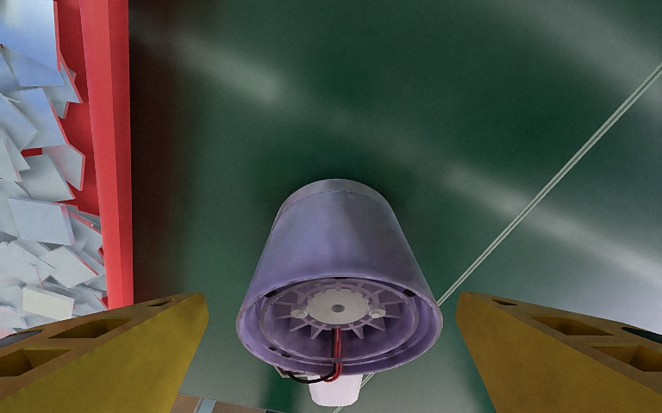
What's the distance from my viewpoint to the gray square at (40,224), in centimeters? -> Depth: 9.2 centimeters.
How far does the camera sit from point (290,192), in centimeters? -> Point (290,192) sits about 10.4 centimeters away.
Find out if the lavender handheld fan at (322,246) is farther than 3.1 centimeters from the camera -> yes
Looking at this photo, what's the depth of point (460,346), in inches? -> Point (460,346) sits about 6.3 inches away.
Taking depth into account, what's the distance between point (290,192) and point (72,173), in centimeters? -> It's about 9.8 centimeters.
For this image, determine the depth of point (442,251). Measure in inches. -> Roughly 4.7 inches.
